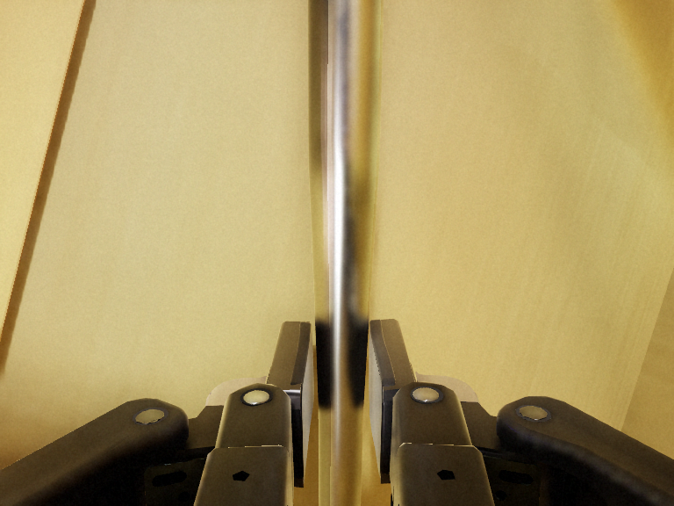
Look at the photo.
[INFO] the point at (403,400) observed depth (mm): 120
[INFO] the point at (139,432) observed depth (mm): 111
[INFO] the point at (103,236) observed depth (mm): 144
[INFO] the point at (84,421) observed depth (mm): 151
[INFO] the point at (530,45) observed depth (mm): 214
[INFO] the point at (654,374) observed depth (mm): 307
